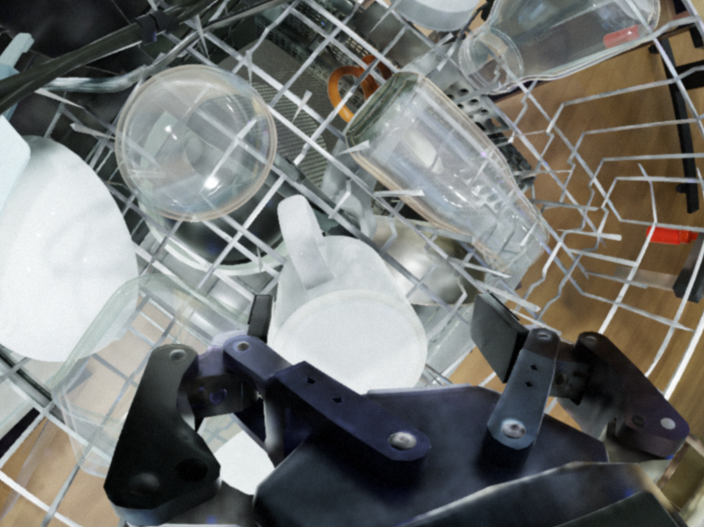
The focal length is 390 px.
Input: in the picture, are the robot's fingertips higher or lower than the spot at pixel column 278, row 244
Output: lower
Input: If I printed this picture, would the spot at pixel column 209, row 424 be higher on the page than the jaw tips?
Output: no
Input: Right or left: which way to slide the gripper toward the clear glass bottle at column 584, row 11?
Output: right
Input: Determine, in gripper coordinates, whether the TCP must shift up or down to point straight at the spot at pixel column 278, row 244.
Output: down
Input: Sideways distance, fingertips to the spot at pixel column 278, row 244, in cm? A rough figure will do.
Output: 6 centimetres to the left
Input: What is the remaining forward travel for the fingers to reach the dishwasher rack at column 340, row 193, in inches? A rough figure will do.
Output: around 7 inches
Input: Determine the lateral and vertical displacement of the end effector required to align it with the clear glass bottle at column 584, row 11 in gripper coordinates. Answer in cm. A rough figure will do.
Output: 11 centimetres to the right, 15 centimetres up
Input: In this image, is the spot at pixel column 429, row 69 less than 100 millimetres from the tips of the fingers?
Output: no
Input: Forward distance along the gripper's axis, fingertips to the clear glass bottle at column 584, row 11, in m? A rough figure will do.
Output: around 0.01 metres
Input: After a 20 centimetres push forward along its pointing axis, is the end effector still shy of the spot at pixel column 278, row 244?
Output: yes
